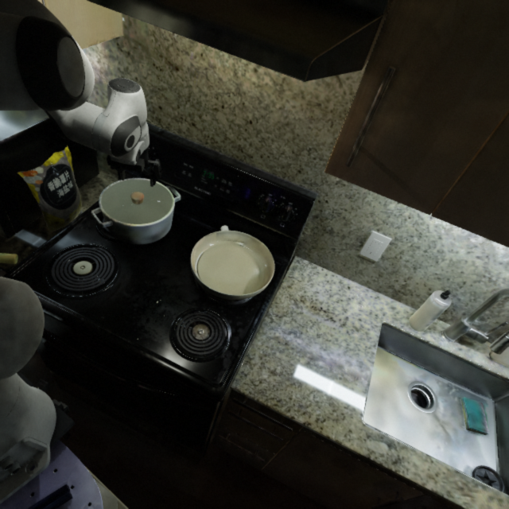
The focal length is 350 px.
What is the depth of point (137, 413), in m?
1.38
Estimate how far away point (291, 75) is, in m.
0.56
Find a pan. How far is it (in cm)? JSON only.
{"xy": [243, 254], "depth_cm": 128.9}
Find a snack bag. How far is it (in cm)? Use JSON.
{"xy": [54, 179], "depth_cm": 116.8}
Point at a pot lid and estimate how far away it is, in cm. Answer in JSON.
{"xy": [130, 196], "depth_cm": 119.3}
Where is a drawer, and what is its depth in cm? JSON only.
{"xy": [259, 456], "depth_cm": 143.5}
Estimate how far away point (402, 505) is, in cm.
117.0
